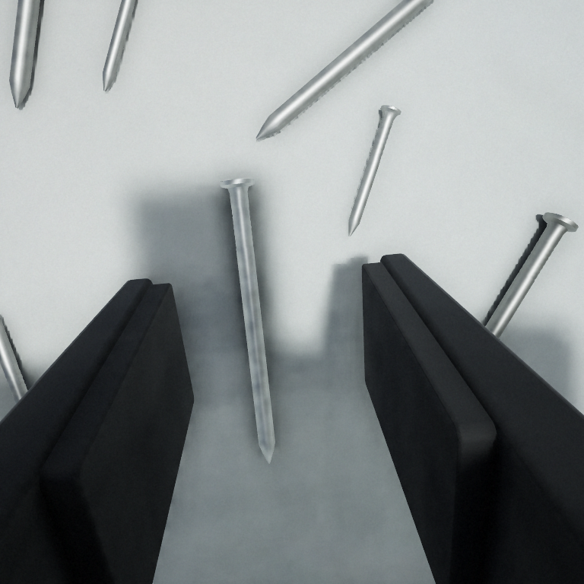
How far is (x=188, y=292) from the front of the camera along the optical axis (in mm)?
95

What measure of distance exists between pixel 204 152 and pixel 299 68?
24 mm

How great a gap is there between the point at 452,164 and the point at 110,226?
0.07 metres

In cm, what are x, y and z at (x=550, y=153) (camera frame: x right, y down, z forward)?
(5.1, -2.8, 9.4)

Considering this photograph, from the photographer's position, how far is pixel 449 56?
91 mm

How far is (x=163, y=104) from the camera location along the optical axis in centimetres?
9.1

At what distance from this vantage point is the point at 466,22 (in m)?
0.09

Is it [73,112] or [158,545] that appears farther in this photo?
[73,112]

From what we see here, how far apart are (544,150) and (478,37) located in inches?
1.00

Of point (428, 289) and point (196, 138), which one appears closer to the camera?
point (428, 289)

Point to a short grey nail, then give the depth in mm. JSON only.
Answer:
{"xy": [387, 113], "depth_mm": 89}

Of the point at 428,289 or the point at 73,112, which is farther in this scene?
the point at 73,112

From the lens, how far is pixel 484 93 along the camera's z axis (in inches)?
3.64

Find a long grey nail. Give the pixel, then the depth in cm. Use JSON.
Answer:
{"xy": [245, 272], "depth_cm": 9.1}

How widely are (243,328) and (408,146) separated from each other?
4.9 cm

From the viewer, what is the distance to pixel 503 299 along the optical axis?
9.5 centimetres

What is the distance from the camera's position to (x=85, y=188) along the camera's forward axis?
3.63 inches

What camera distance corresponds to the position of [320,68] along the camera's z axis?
91mm

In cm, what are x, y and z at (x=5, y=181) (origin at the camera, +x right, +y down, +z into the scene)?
(-5.6, -2.1, 9.2)
